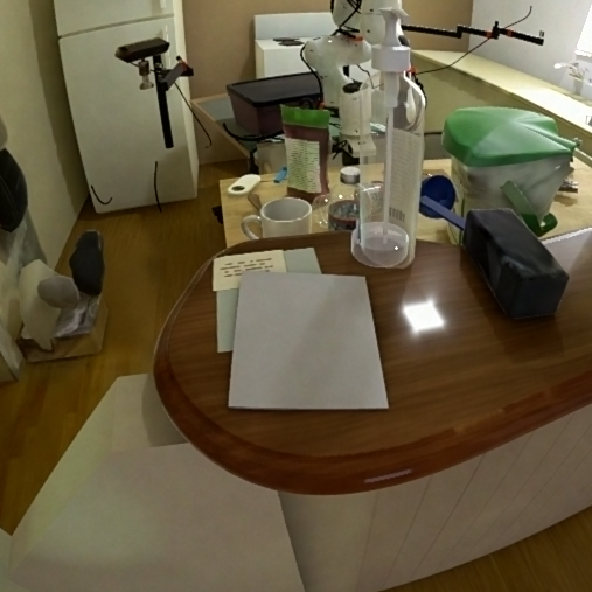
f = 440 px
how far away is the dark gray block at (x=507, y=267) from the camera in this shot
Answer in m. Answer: 0.385
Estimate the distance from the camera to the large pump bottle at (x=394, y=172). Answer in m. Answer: 0.394
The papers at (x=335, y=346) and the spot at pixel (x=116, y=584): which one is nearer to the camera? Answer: papers at (x=335, y=346)
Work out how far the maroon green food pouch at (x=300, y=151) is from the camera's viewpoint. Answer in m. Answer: 0.853
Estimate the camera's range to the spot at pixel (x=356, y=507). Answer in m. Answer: 0.570
